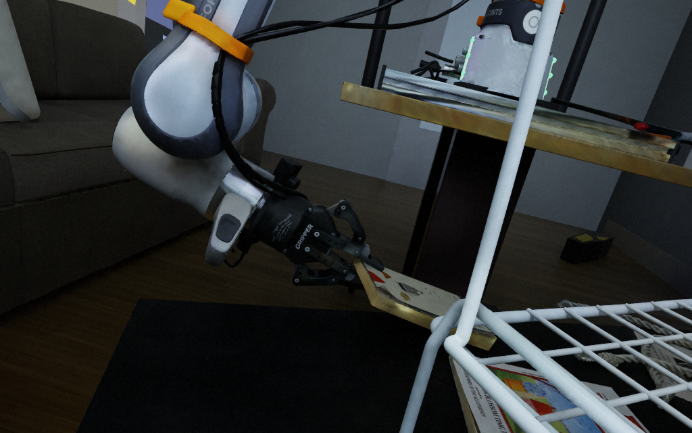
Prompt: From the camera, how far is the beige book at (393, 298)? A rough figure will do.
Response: 45 cm

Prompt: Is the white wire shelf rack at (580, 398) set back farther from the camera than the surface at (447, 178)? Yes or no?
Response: No

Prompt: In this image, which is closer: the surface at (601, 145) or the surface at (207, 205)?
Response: The surface at (207, 205)

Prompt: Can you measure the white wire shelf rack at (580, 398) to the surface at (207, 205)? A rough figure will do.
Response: 41 cm

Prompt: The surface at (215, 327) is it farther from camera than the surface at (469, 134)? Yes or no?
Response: No

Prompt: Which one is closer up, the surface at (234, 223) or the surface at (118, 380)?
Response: The surface at (118, 380)

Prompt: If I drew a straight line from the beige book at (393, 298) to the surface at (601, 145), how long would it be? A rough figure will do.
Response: 46 cm

